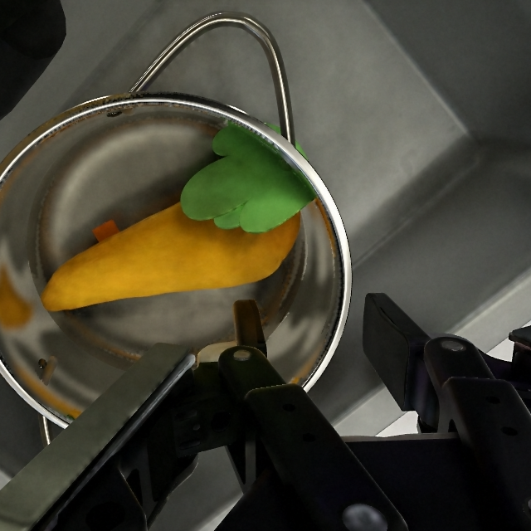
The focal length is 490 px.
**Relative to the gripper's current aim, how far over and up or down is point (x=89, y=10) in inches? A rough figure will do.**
left 3, up 4

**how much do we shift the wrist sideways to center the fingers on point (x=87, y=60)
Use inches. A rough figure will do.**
left 3

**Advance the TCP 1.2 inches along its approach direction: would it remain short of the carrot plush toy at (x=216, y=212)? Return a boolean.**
false

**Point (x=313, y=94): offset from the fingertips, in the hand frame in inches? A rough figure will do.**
right 0, up 3, forward 2

